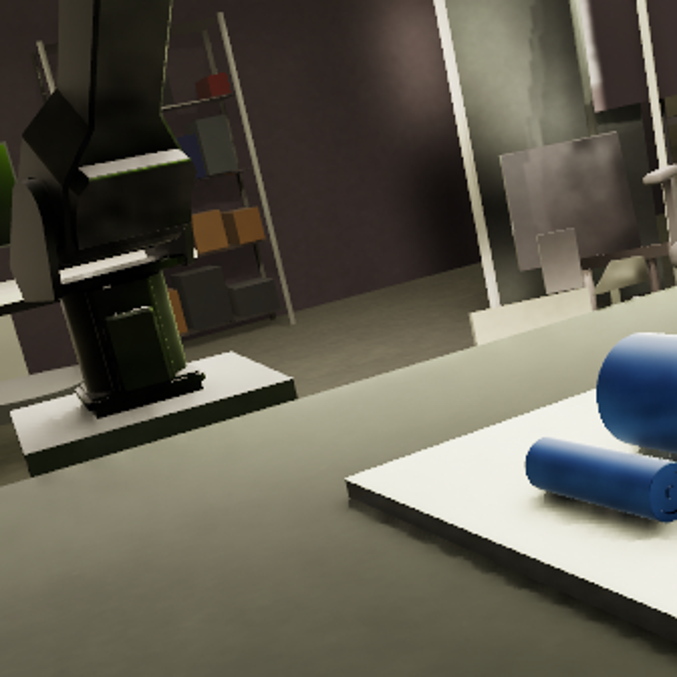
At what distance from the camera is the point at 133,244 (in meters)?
0.588

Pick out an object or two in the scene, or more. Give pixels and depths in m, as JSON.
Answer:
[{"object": "thin blue cylinder", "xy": [645, 478], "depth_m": 0.256}]

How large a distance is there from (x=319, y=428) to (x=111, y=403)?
6.88 inches

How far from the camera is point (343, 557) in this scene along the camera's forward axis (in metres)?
0.303

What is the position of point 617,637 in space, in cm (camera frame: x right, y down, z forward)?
(5.8, 6.3, 22.1)

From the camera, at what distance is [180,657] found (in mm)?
262

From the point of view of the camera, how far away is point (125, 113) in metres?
0.541

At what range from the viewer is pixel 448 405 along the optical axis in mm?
444

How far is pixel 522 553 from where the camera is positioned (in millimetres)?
261

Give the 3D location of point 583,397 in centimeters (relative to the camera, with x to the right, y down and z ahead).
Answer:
(8.8, 2.1, 38.7)

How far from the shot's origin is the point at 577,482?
27.8 centimetres

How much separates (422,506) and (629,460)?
2.69 inches

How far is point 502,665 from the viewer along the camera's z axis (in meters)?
0.221
